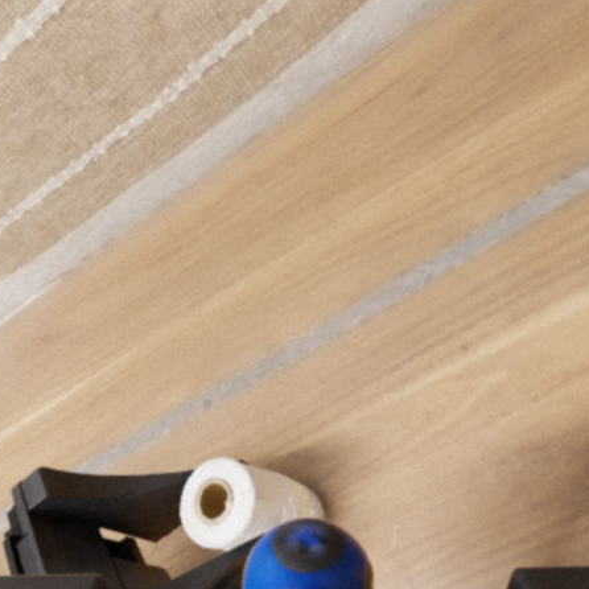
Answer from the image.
[request] Camera-to-pixel (277, 65) range?
[reply] 20.3 inches.
[request] Camera-to-pixel (283, 20) range?
[reply] 19.2 inches.
[request] Camera-to-white spool at pixel (251, 503) range?
[reply] 9.5 inches.
[request] Camera-to-pixel (349, 280) range?
[reply] 16.1 inches.
